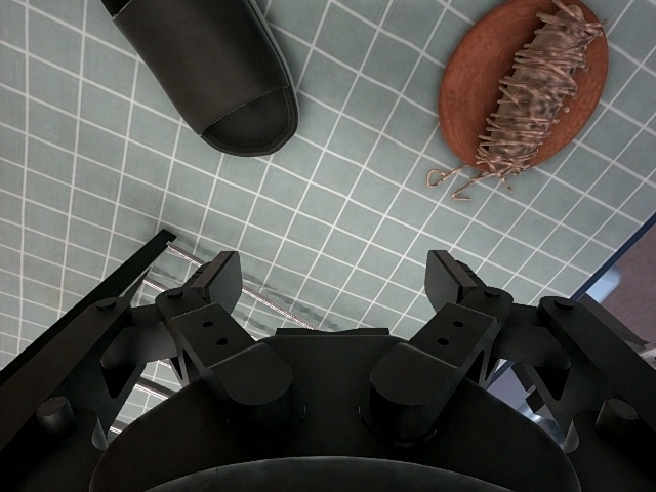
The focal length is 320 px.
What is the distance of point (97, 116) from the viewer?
32.2cm

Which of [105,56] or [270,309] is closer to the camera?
[105,56]

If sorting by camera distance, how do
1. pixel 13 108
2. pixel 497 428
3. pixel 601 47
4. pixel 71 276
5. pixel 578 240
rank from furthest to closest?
1. pixel 71 276
2. pixel 578 240
3. pixel 13 108
4. pixel 601 47
5. pixel 497 428

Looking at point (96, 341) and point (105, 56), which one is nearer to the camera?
point (96, 341)

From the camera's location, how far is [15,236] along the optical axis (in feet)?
1.264

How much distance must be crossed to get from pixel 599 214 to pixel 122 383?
468 millimetres

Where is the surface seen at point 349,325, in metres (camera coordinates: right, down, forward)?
(0.029, 0.110, 0.448)

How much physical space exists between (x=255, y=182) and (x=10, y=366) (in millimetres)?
241

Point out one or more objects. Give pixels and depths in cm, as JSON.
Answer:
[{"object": "black slipper", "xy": [243, 79], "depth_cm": 26.2}]

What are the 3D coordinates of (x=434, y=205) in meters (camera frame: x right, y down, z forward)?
(0.120, -0.046, 0.365)

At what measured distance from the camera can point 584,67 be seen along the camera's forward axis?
0.273 m

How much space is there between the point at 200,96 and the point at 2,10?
0.197 m

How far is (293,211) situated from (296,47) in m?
0.161

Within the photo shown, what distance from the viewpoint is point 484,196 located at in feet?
1.181

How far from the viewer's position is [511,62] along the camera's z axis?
292 millimetres

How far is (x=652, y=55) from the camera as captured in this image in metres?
0.296

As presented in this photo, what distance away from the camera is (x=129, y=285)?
29.4 centimetres

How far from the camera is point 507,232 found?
0.380 metres
